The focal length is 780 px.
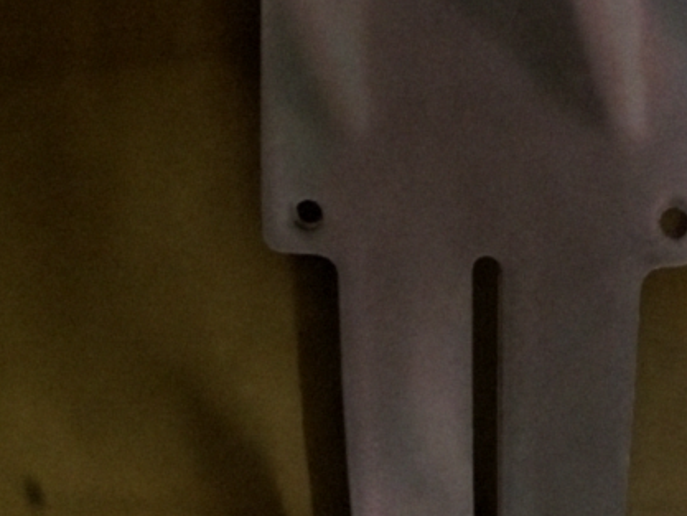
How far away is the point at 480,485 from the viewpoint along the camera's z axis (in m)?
0.122

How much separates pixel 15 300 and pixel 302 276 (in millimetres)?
55

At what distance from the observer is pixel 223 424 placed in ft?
0.425

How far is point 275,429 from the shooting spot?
12.8 cm

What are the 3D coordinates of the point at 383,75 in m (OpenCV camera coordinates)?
(0.005, -0.023, 0.098)

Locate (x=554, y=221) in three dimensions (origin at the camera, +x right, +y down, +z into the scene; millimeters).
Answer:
(27, -5, 97)

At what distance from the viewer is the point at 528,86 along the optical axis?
9.4 cm

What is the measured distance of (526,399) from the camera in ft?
0.335

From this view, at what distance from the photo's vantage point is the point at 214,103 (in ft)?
0.392

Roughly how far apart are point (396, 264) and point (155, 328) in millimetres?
48

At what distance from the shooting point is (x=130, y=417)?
0.438ft

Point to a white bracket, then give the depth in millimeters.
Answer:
[430,149], 98 millimeters

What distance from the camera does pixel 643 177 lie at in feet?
0.307

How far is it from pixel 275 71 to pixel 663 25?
1.97 inches

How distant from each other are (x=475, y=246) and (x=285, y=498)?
5.9 centimetres
